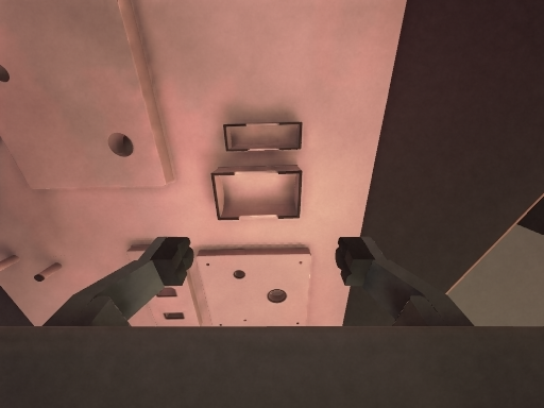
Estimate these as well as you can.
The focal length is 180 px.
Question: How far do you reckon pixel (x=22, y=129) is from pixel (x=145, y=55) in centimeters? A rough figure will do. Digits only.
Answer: 10

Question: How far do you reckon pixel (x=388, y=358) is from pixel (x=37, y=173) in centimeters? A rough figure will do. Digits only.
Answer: 23

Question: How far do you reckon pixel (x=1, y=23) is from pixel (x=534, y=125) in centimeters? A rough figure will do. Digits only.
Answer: 36

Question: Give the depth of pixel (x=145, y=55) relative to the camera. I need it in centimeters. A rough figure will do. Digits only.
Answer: 12

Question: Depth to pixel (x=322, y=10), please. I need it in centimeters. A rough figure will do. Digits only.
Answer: 11

